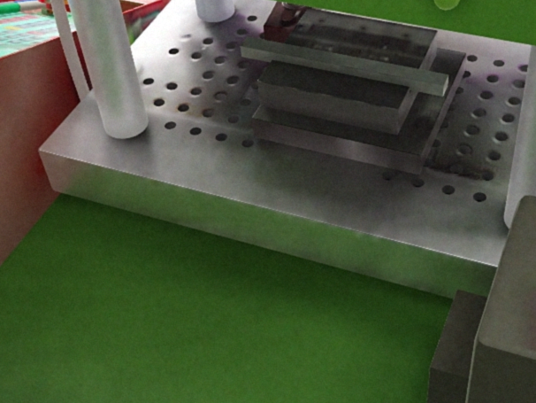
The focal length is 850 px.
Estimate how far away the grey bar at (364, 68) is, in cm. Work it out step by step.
Actual span ~ 18.3 cm
Edge pixels: (240, 45), (447, 85)
Span in the image = sqrt((447 - 240)**2 + (85 - 45)**2) = 211 px
Distance = focal length * actual span / span in the image = 850 * 18.3 / 211 = 73.7 cm
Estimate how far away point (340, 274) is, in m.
0.69
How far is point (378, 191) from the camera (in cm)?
68.3
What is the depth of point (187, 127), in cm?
75.3
